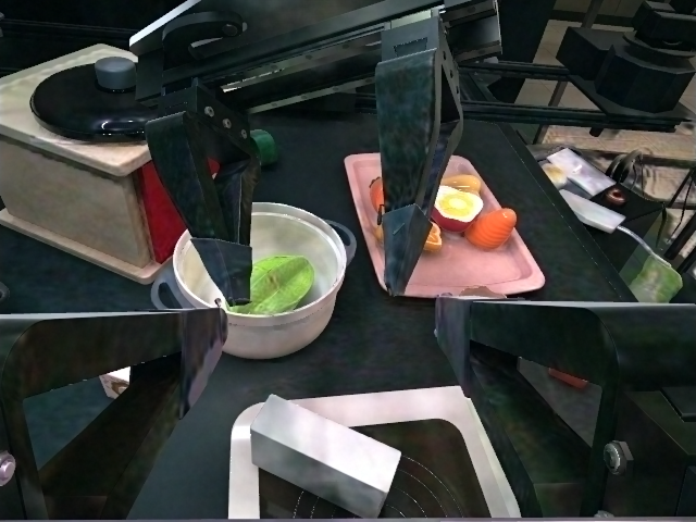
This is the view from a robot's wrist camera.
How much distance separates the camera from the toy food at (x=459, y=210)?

~0.444m

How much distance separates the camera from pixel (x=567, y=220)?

~0.501m

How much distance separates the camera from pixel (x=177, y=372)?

~0.114m

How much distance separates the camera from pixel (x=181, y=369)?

~0.112m

